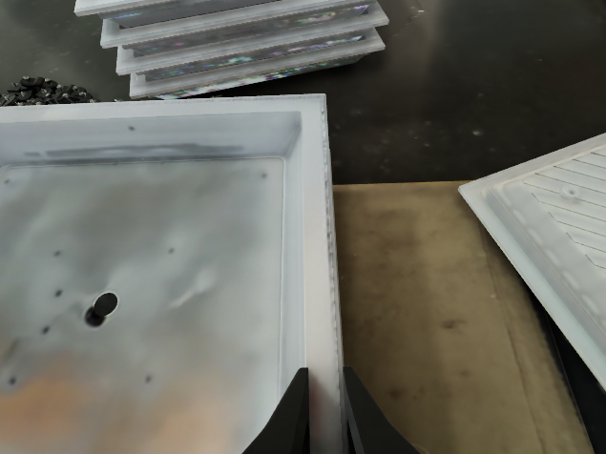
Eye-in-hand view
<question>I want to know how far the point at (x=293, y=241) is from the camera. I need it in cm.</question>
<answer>Roughly 14.0 cm</answer>
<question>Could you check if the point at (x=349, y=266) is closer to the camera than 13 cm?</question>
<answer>No</answer>
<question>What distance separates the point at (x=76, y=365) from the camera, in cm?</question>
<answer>Roughly 12.9 cm</answer>
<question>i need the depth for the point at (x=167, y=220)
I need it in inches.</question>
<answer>Roughly 6.1 in</answer>
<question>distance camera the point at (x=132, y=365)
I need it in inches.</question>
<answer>Roughly 5.0 in</answer>
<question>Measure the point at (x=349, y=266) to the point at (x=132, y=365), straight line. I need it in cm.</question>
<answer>Roughly 11.4 cm</answer>
